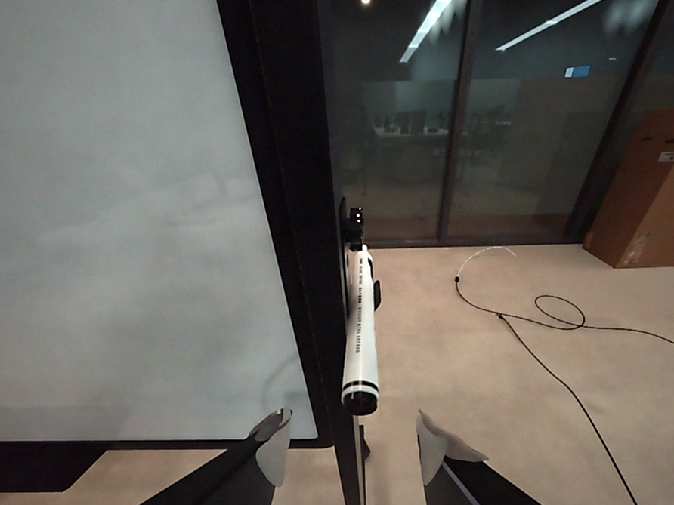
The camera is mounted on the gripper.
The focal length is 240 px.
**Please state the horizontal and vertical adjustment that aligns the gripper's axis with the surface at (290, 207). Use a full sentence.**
To center the surface at (290, 207) on the tool axis, the gripper moves 3 centimeters left and 8 centimeters up.

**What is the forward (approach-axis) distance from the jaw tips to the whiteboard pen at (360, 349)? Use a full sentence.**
Projected onto the approach axis, the distance from the fingertips to the whiteboard pen at (360, 349) comes to 3 centimeters.

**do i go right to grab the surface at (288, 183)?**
nope

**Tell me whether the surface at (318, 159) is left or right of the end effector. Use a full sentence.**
With respect to the fingers, the surface at (318, 159) is located on the left.

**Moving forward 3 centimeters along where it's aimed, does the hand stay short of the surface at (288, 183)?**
nope

